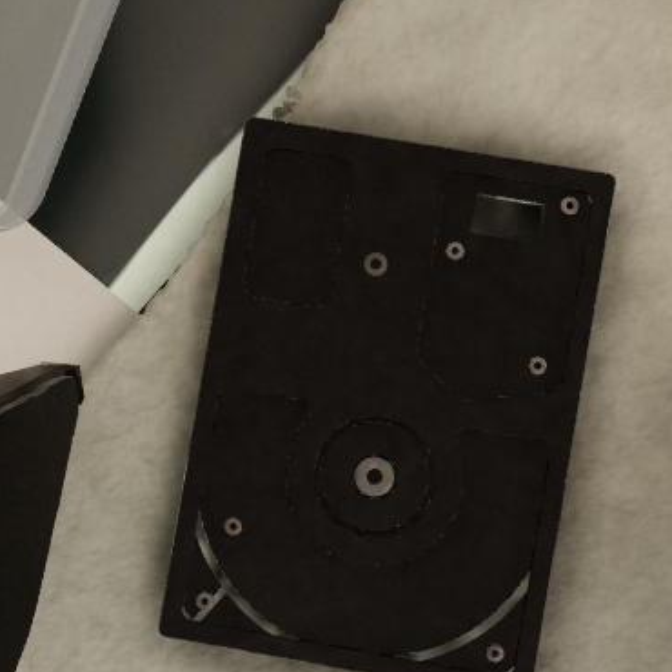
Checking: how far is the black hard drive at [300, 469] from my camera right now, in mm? 154 millimetres
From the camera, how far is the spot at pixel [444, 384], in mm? 154 millimetres
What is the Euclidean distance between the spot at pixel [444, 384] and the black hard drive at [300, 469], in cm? 3 centimetres
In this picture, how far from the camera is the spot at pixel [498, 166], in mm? 155 millimetres
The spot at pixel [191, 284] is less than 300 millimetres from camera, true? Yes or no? Yes
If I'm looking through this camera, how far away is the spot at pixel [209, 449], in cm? 16 centimetres
